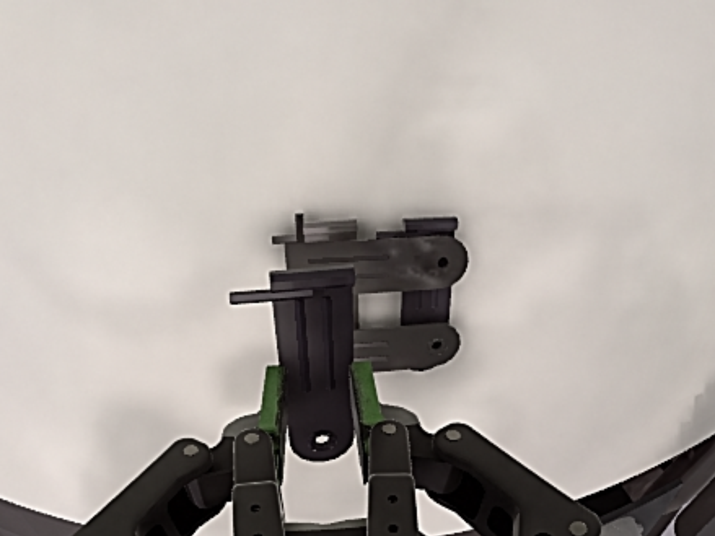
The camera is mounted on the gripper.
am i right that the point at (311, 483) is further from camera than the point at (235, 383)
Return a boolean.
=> true
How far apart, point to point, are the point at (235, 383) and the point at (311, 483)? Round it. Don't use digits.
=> eleven centimetres
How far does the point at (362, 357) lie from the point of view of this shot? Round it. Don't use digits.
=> twenty-three centimetres
